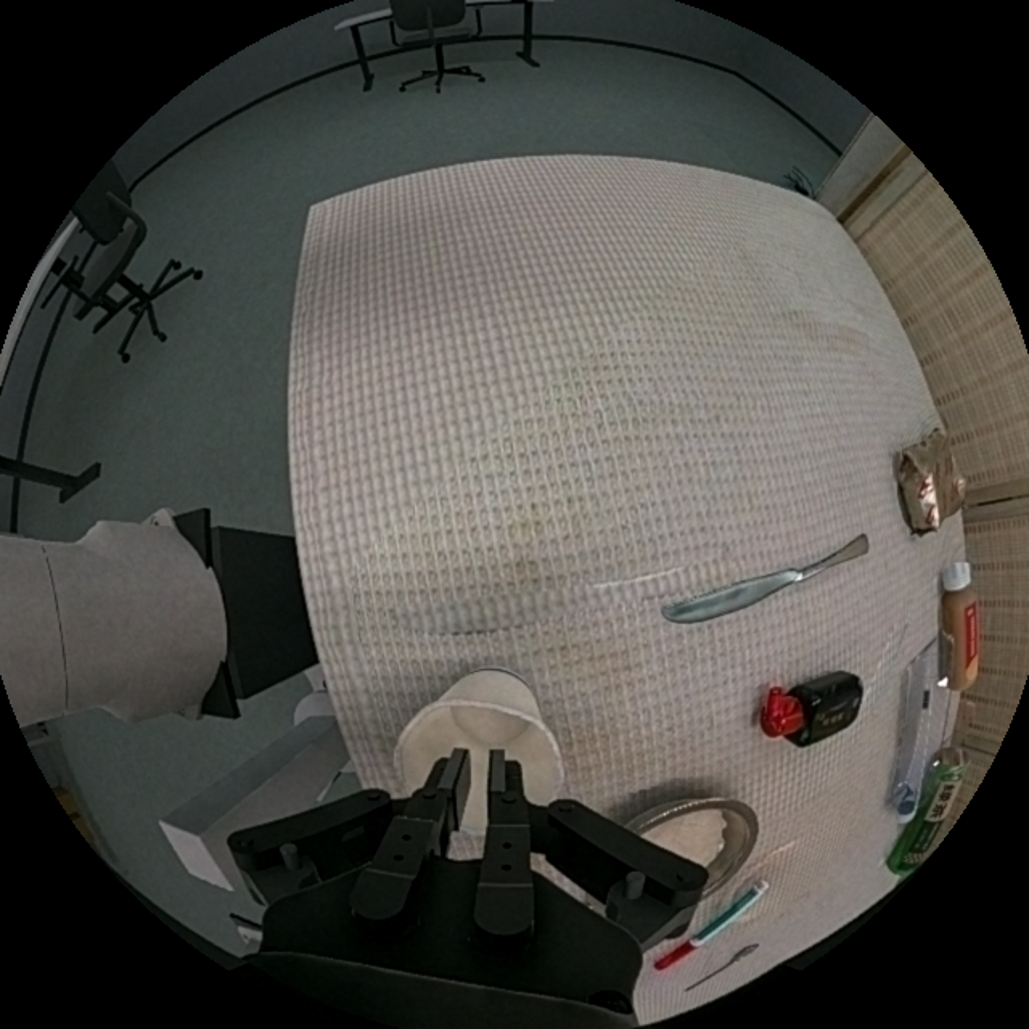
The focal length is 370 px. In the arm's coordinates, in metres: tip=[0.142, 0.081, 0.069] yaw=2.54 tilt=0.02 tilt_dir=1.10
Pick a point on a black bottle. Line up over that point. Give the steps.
Black bottle: pixel (830, 711)
Going straight down, the gripper lands at: (489, 710)
Error right in the picture ≈ 0.248 m
Error up in the picture ≈ -0.027 m
Picture right, in the arm's axes = (cos(yaw), sin(yaw)) = (cos(2.54), sin(2.54)) = (-0.824, 0.566)
Picture up, in the arm's axes = (-sin(yaw), cos(yaw)) = (-0.566, -0.824)
Move = error right × picture right + error up × picture up = 0.248 × (-0.824, 0.566) + (-0.027) × (-0.566, -0.824) = (-0.189, 0.163) m
Target = tip + move = (0.142, 0.081) + (-0.189, 0.163) = (-0.047, 0.244) m
Length of the move = √((-0.189)² + 0.163²) = 0.250 m
Lined up to begin with (within 0.02 m)? 0.250 ≥ 0.02, so no
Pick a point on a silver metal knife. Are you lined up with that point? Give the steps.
Silver metal knife: pixel (676, 611)
Going straight down, the gripper lands at: (489, 710)
Error right in the picture ≈ 0.120 m
Error up in the picture ≈ 0.059 m
Picture right, in the arm's axes = (cos(yaw), sin(yaw)) = (cos(2.54), sin(2.54)) = (-0.824, 0.566)
Picture up, in the arm's axes = (-sin(yaw), cos(yaw)) = (-0.566, -0.824)
Move = error right × picture right + error up × picture up = 0.120 × (-0.824, 0.566) + 0.059 × (-0.566, -0.824) = (-0.132, 0.019) m
Target = tip + move = (0.142, 0.081) + (-0.132, 0.019) = (0.010, 0.100) m
Length of the move = √((-0.132)² + 0.019²) = 0.133 m
Lined up (within 0.02 m)? 0.133 ≥ 0.02, so no
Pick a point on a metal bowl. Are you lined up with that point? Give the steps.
Metal bowl: pixel (737, 848)
Going straight down, the gripper lands at: (489, 710)
Error right in the picture ≈ 0.187 m
Error up in the picture ≈ -0.141 m
Picture right, in the arm's axes = (cos(yaw), sin(yaw)) = (cos(2.54), sin(2.54)) = (-0.824, 0.566)
Picture up, in the arm's axes = (-sin(yaw), cos(yaw)) = (-0.566, -0.824)
Move = error right × picture right + error up × picture up = 0.187 × (-0.824, 0.566) + (-0.141) × (-0.566, -0.824) = (-0.074, 0.222) m
Target = tip + move = (0.142, 0.081) + (-0.074, 0.222) = (0.068, 0.303) m
Length of the move = √((-0.074)² + 0.222²) = 0.234 m
Lined up (within 0.02 m)? 0.234 ≥ 0.02, so no
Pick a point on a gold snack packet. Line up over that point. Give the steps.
Gold snack packet: pixel (925, 486)
Going straight down, the gripper lands at: (489, 710)
Error right in the picture ≈ 0.409 m
Error up in the picture ≈ 0.145 m
Picture right, in the arm's axes = (cos(yaw), sin(yaw)) = (cos(2.54), sin(2.54)) = (-0.824, 0.566)
Picture up, in the arm's axes = (-sin(yaw), cos(yaw)) = (-0.566, -0.824)
Move = error right × picture right + error up × picture up = 0.409 × (-0.824, 0.566) + 0.145 × (-0.566, -0.824) = (-0.419, 0.112) m
Target = tip + move = (0.142, 0.081) + (-0.419, 0.112) = (-0.277, 0.193) m
Length of the move = √((-0.419)² + 0.112²) = 0.434 m
Lined up to begin with (within 0.02 m)? 0.434 ≥ 0.02, so no
